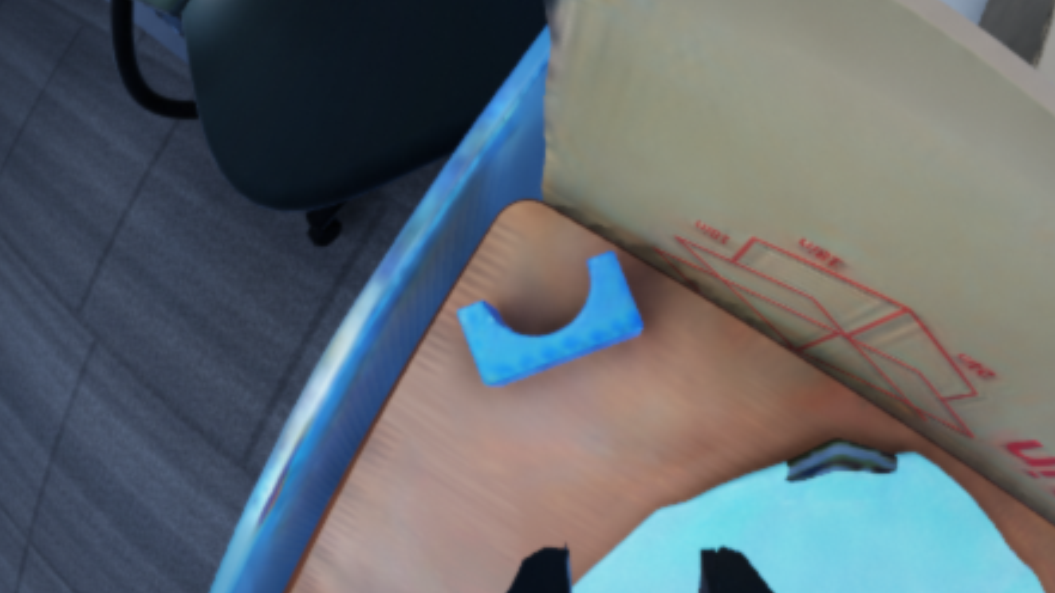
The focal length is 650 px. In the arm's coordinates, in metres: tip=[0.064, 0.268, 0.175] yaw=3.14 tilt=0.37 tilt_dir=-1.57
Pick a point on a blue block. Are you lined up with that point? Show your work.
Blue block: at (606, 307)
Going straight down, the gripper lands at: (627, 512)
Gap right in the picture ≈ -0.008 m
Gap up in the picture ≈ 0.077 m
Picture right, in the arm's axes = (cos(yaw), sin(yaw)) = (cos(3.14), sin(3.14)) = (-1.000, 0.002)
Picture up, in the arm's axes = (-sin(yaw), cos(yaw)) = (-0.002, -1.000)
Move = gap right × picture right + gap up × picture up = -0.008 × (-1.000, 0.002) + 0.077 × (-0.002, -1.000) = (0.008, -0.077) m
Target = tip + move = (0.064, 0.268) + (0.008, -0.077) = (0.072, 0.191) m
Length of the move = √(0.008² + (-0.077)²) = 0.077 m
Lined up (within 0.02 m)? 0.077 ≥ 0.02, so no
